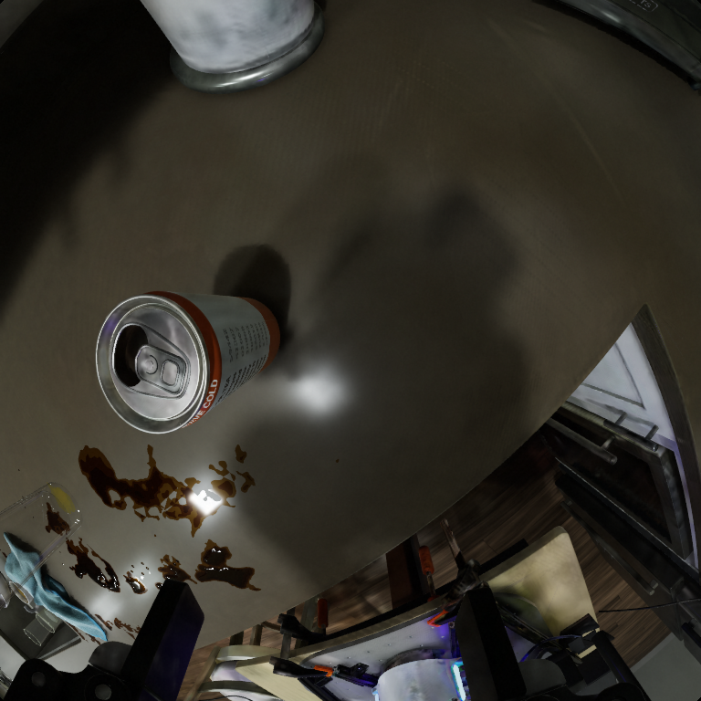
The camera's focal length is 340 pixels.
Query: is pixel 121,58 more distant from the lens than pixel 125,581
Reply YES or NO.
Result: NO.
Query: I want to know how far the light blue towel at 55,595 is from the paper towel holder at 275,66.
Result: 702 millimeters.
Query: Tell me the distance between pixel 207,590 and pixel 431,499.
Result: 257 millimeters.
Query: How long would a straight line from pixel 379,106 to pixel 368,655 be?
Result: 743 millimeters.
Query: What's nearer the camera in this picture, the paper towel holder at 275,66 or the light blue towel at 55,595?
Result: The paper towel holder.
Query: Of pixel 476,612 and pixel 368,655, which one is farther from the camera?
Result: Pixel 368,655.
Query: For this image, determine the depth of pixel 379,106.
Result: 222 millimeters.
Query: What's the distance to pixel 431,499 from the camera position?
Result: 263 millimeters.
